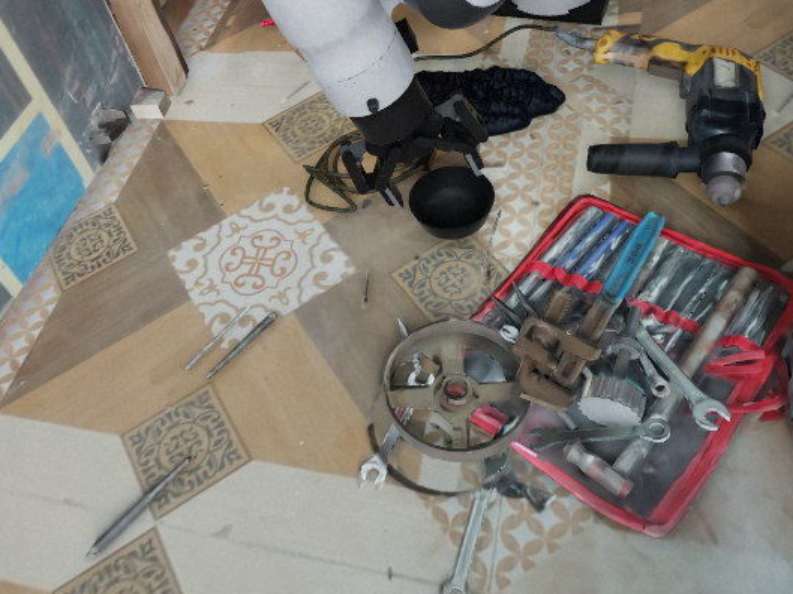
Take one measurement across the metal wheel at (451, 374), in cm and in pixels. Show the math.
Real size ≈ 15.1 cm
Opposite edges: (439, 321), (472, 461)
Size in pixels = √((472 - 439)² + (461 - 321)²) = 144 px
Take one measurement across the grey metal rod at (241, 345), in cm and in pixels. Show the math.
Real size ≈ 10.9 cm
Opposite edges: (206, 379), (277, 312)
Size in pixels = √((277 - 206)² + (379 - 312)²) = 98 px
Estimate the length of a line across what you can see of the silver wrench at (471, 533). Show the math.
Real size ≈ 11.9 cm
Opposite edges: (457, 587), (492, 460)
Size in pixels = √((492 - 457)² + (587 - 460)²) = 132 px
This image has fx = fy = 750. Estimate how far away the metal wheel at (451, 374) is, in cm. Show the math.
Depth = focal length · real size / size in pixels = 750 · 15.1 / 144 = 78.6 cm
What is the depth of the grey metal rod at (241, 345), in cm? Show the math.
Depth = focal length · real size / size in pixels = 750 · 10.9 / 98 = 83.4 cm
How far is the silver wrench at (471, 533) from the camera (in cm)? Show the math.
Depth = focal length · real size / size in pixels = 750 · 11.9 / 132 = 67.6 cm
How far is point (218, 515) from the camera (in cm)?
73.8
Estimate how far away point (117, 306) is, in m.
0.93
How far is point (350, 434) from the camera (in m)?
0.77
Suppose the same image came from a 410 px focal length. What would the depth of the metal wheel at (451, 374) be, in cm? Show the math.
Depth = focal length · real size / size in pixels = 410 · 15.1 / 144 = 43.0 cm
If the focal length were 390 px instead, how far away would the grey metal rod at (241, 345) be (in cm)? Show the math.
Depth = focal length · real size / size in pixels = 390 · 10.9 / 98 = 43.4 cm
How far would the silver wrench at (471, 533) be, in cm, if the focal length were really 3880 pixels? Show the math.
Depth = focal length · real size / size in pixels = 3880 · 11.9 / 132 = 349.8 cm
